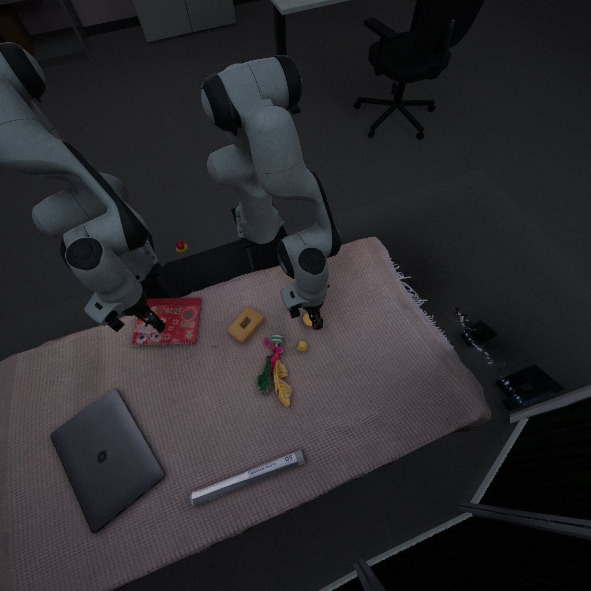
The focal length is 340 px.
Please compare the yellow sponge block at column 246, row 333 and the long silver tube at column 208, row 496 and say which is nearer to the camera.

The long silver tube

which of the grey laptop at column 90, row 456 and pixel column 301, row 176 does the camera see from farther away

The grey laptop at column 90, row 456

What's the as-the-crow-flies distance from pixel column 246, row 165 to the long silver tube at column 208, row 496? Roughly is fine.

About 92 cm

quick q: pixel column 250, row 477 farther from cam than pixel column 120, row 294? True or false?

True

Guess how far the colourful feather shuttlecock at column 280, row 386 is from the lens. Roughly is fine.

About 105 cm

What is the depth value of pixel column 243, row 473? Roughly is fine.

About 93 cm

Pixel column 115, row 474 is how far from the camera? Roughly is fine.

About 95 cm

